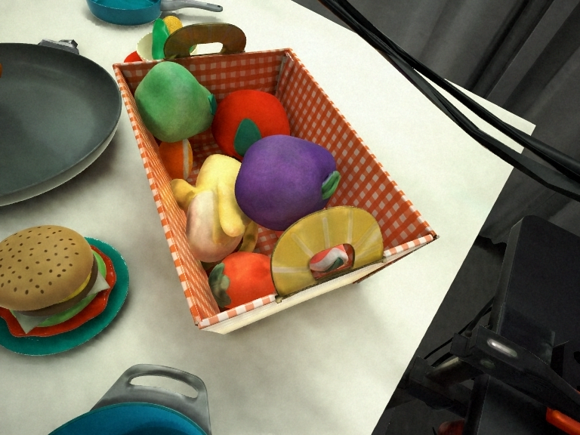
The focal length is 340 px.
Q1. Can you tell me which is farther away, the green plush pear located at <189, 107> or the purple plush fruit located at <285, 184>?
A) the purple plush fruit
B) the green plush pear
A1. B

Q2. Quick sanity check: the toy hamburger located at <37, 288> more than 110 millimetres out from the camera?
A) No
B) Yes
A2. B

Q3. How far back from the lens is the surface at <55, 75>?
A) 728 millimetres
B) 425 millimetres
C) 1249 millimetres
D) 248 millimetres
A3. B

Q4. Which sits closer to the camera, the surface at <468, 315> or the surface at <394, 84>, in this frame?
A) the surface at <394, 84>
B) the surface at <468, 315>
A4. A

